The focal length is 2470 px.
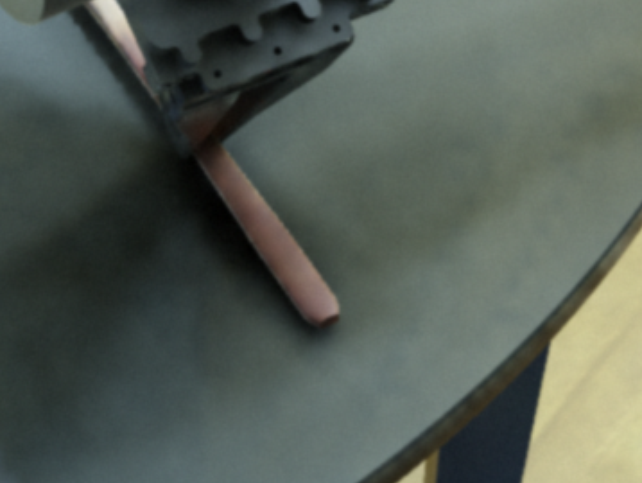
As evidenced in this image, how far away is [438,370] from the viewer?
75.4cm

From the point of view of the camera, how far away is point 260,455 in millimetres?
730

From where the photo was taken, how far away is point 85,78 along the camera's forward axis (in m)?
0.83

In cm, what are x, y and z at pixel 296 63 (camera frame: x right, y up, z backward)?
(-0.7, 5.3, -73.3)

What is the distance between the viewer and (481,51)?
0.85 m

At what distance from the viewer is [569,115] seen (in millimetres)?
829

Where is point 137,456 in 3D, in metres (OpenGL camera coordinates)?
(-0.054, -0.064, -0.727)

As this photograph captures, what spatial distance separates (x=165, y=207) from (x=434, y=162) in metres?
0.09

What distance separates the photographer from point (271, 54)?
0.72 m

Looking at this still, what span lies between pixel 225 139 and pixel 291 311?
0.07 meters

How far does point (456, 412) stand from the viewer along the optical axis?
74.7 centimetres

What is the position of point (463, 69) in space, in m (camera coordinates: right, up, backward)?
(0.048, 0.058, -0.840)

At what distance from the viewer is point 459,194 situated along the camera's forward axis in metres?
0.80

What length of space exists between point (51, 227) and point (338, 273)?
0.304ft

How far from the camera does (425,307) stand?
0.77 meters
